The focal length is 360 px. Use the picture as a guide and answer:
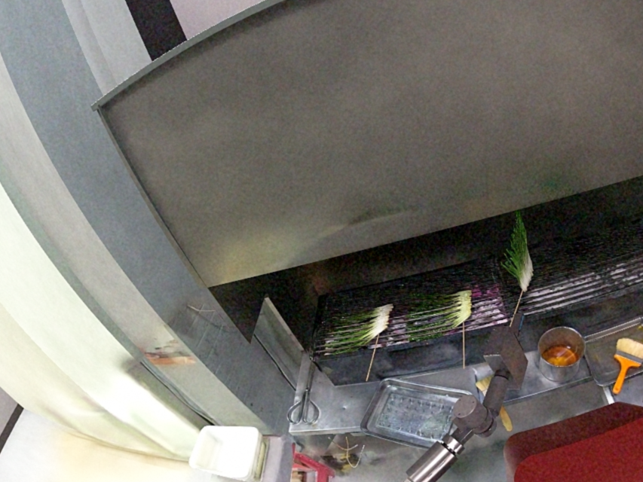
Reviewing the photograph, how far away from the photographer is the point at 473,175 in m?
0.623

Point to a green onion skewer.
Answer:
[523,283]

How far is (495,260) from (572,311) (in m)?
0.318

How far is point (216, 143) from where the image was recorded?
0.656 meters

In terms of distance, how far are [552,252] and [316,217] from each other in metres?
0.778

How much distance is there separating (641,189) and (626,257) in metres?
0.438

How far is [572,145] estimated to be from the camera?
55.3 cm

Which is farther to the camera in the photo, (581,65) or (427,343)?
(427,343)

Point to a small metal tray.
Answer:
(601, 355)

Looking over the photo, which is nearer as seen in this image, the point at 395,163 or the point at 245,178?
the point at 395,163

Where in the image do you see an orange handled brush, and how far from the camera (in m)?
(625, 348), 0.737 m

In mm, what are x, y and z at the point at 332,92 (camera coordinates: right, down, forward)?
(17, -254, 576)

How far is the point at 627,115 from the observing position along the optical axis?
0.491 metres

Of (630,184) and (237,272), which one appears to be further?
(630,184)

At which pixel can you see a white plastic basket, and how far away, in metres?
(247, 449), 1.306 metres

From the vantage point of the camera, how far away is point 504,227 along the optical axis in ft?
4.065

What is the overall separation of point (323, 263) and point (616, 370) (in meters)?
1.131

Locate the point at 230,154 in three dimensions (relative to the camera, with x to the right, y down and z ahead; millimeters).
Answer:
(-178, -166, 666)

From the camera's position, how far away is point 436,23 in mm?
484

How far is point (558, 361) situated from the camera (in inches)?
32.31

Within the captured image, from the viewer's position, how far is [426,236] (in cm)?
131.0
